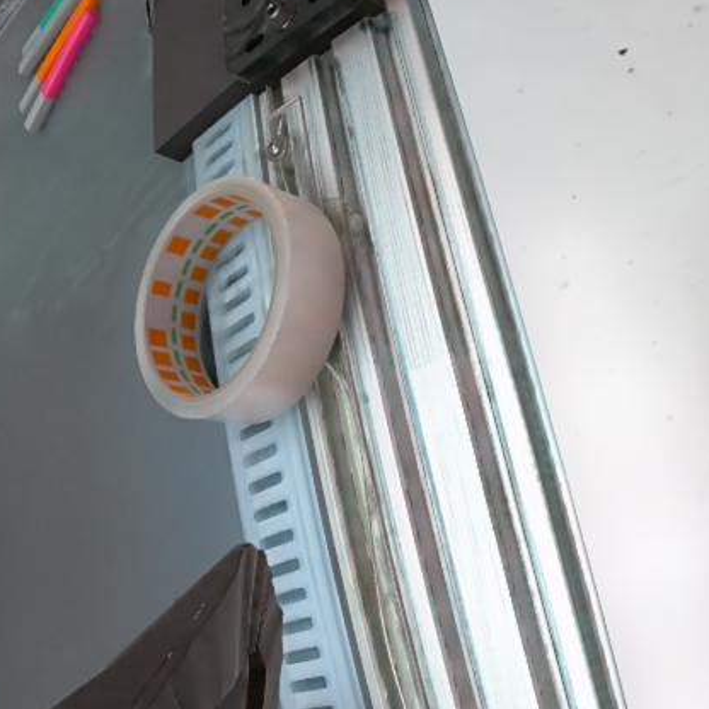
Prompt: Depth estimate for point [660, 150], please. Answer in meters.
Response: 0.202

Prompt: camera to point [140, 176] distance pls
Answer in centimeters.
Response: 39.5

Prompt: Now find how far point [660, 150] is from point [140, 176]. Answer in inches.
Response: 11.1

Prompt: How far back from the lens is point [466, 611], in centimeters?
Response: 22.4

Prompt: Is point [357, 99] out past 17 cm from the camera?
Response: yes

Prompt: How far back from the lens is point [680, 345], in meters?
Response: 0.189

